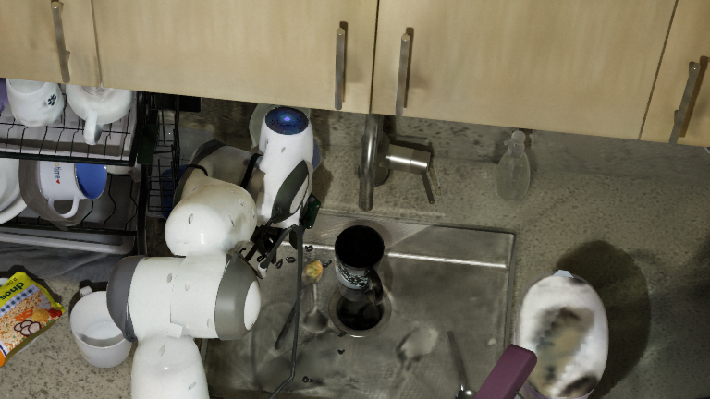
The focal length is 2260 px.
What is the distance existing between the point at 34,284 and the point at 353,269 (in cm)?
54.7

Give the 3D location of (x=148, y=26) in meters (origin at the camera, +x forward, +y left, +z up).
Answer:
(3.226, 0.296, 0.248)

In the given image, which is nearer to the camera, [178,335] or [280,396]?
[178,335]

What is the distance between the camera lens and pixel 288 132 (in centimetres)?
348.5

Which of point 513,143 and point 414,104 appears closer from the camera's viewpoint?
point 414,104

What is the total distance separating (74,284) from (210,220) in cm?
76.3

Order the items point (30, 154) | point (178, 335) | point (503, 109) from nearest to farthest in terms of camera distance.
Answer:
1. point (178, 335)
2. point (503, 109)
3. point (30, 154)

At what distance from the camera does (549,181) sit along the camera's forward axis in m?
4.004

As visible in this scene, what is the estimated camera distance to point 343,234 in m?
3.930

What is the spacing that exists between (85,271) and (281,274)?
38.4cm

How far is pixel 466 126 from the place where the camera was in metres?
3.920

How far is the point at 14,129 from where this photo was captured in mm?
3716

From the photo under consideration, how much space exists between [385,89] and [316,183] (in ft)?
2.287

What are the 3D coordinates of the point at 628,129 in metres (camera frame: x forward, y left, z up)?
(3.340, -0.405, 0.103)

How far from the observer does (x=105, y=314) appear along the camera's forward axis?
3.802 meters

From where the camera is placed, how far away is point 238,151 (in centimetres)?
350.4

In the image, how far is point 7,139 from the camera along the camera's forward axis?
370.9 centimetres
